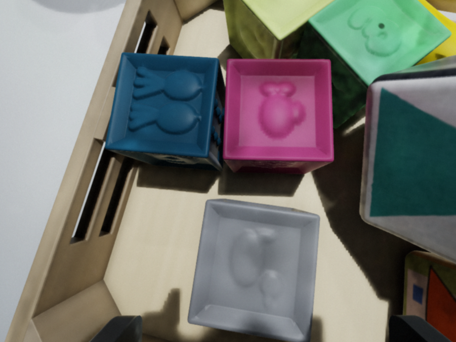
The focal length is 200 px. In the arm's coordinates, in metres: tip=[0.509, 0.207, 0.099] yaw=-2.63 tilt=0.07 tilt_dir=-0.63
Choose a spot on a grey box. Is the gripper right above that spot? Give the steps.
Grey box: at (265, 281)
Where the gripper would land: (260, 286)
Offset right in the picture ≈ 0.002 m
Offset up in the picture ≈ 0.002 m
Picture right, in the arm's axes = (cos(yaw), sin(yaw)) = (cos(-2.63), sin(-2.63)) = (-0.872, -0.490)
Picture up, in the arm's axes = (-sin(yaw), cos(yaw)) = (0.490, -0.872)
Move = offset right × picture right + offset up × picture up = 0.002 × (-0.872, -0.490) + 0.002 × (0.490, -0.872) = (-0.001, -0.003) m
Goal = tip + move = (0.509, 0.207) + (-0.001, -0.003) = (0.508, 0.204) m
Distance to move = √((-0.001)² + (-0.003)²) = 0.003 m
Lined up (within 0.02 m)? 0.003 < 0.02, so yes
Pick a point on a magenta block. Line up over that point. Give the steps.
Magenta block: at (284, 112)
Where the gripper would land: (260, 286)
Offset right in the picture ≈ 0.013 m
Offset up in the picture ≈ 0.082 m
Picture right, in the arm's axes = (cos(yaw), sin(yaw)) = (cos(-2.63), sin(-2.63)) = (-0.872, -0.490)
Picture up, in the arm's axes = (-sin(yaw), cos(yaw)) = (0.490, -0.872)
Move = offset right × picture right + offset up × picture up = 0.013 × (-0.872, -0.490) + 0.082 × (0.490, -0.872) = (0.029, -0.078) m
Goal = tip + move = (0.509, 0.207) + (0.029, -0.078) = (0.538, 0.129) m
Distance to move = √(0.029² + (-0.078)²) = 0.083 m
Lined up before the move (within 0.02 m)? 0.083 ≥ 0.02, so no
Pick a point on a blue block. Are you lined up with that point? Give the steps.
Blue block: at (175, 97)
Where the gripper would land: (260, 286)
Offset right in the picture ≈ -0.043 m
Offset up in the picture ≈ 0.092 m
Picture right, in the arm's axes = (cos(yaw), sin(yaw)) = (cos(-2.63), sin(-2.63)) = (-0.872, -0.490)
Picture up, in the arm's axes = (-sin(yaw), cos(yaw)) = (0.490, -0.872)
Move = offset right × picture right + offset up × picture up = -0.043 × (-0.872, -0.490) + 0.092 × (0.490, -0.872) = (0.083, -0.059) m
Goal = tip + move = (0.509, 0.207) + (0.083, -0.059) = (0.592, 0.148) m
Distance to move = √(0.083² + (-0.059)²) = 0.102 m
Lined up (within 0.02 m)? 0.102 ≥ 0.02, so no
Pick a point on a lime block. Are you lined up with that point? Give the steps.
Lime block: at (261, 29)
Where the gripper would land: (260, 286)
Offset right in the picture ≈ 0.003 m
Offset up in the picture ≈ 0.140 m
Picture right, in the arm's axes = (cos(yaw), sin(yaw)) = (cos(-2.63), sin(-2.63)) = (-0.872, -0.490)
Picture up, in the arm's axes = (-sin(yaw), cos(yaw)) = (0.490, -0.872)
Move = offset right × picture right + offset up × picture up = 0.003 × (-0.872, -0.490) + 0.140 × (0.490, -0.872) = (0.066, -0.124) m
Goal = tip + move = (0.509, 0.207) + (0.066, -0.124) = (0.575, 0.083) m
Distance to move = √(0.066² + (-0.124)²) = 0.140 m
Lined up (within 0.02 m)? 0.140 ≥ 0.02, so no
